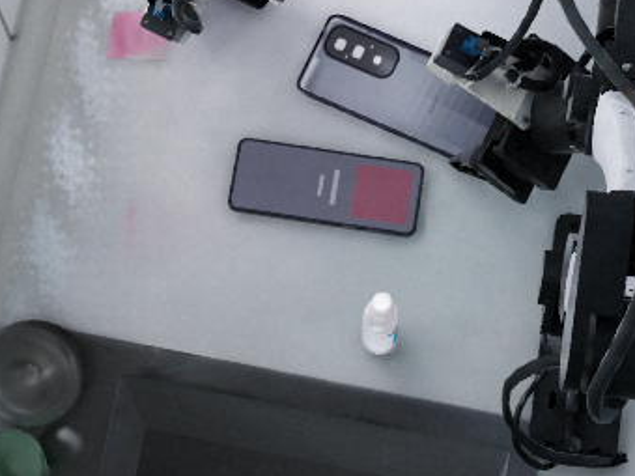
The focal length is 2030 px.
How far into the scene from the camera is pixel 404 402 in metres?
1.62

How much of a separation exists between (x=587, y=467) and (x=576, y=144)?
251 mm

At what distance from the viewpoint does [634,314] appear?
3.862ft

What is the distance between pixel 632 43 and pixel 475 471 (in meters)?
0.42

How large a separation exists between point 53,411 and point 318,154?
0.30 m

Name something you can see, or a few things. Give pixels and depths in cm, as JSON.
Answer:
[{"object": "sink strainer lid", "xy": [45, 355], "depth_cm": 162.8}, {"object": "grey phone", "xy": [288, 178], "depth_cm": 166.7}]

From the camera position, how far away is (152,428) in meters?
1.84

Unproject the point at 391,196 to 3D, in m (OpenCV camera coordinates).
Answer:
(0.060, -0.034, 1.662)

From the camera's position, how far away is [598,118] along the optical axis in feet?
4.63

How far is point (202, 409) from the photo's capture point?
170.6cm

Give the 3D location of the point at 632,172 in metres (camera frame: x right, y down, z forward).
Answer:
(0.200, -0.042, 1.296)

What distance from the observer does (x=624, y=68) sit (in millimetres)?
1445

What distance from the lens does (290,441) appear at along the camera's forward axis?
1763mm

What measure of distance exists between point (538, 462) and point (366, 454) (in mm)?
193

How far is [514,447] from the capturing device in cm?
158.0
